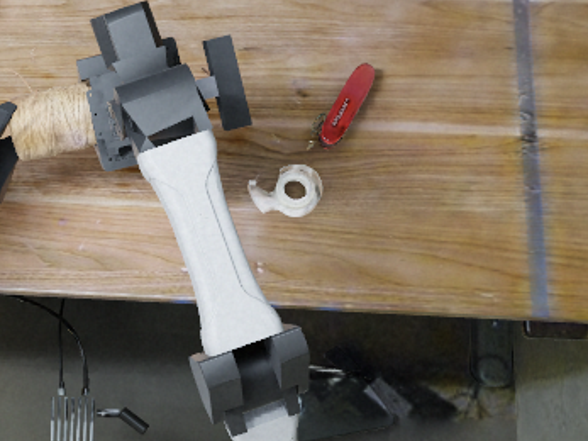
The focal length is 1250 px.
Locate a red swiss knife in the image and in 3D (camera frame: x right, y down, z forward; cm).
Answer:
(338, 112), at (5.0, -12.7, 149.1)

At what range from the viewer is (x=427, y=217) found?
150.4 centimetres

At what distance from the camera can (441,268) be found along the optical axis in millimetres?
1491

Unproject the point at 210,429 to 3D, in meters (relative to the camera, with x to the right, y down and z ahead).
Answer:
(-0.152, 0.375, 2.281)

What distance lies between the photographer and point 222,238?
1047 mm

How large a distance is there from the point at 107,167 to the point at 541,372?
117.6 centimetres

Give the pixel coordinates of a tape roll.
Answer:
[287,204]

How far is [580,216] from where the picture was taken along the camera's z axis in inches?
59.99

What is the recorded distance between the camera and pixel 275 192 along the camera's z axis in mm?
1490

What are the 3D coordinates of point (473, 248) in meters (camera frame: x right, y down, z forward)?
(0.203, 0.031, 1.501)

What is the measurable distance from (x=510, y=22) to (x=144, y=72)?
62.7cm

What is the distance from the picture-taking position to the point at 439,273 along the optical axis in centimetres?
149.0

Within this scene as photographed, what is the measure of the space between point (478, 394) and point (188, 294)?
102.5 cm

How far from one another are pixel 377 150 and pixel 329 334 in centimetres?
87.8

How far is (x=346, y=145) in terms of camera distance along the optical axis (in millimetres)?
1515

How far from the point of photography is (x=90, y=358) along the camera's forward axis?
2.286 metres
